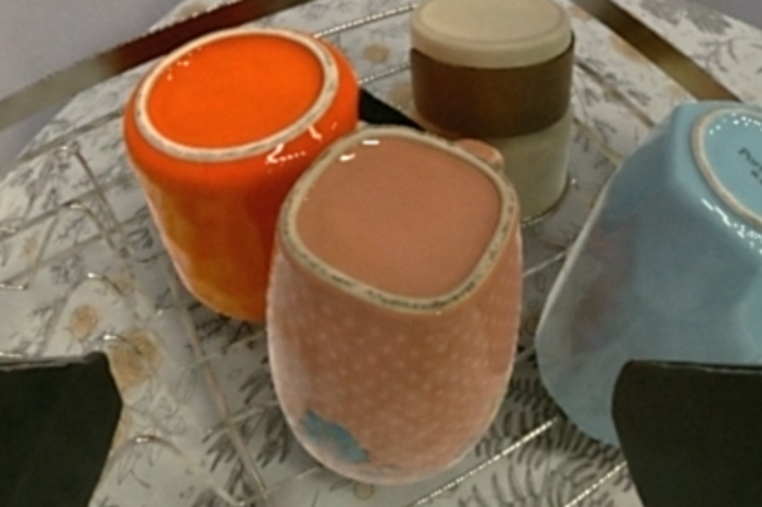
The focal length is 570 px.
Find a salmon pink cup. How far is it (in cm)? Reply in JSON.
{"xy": [437, 304], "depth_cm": 11.0}
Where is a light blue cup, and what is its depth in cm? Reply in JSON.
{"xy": [757, 201], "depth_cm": 11.7}
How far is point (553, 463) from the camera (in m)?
0.21
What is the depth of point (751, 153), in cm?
12.6
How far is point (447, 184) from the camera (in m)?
0.13
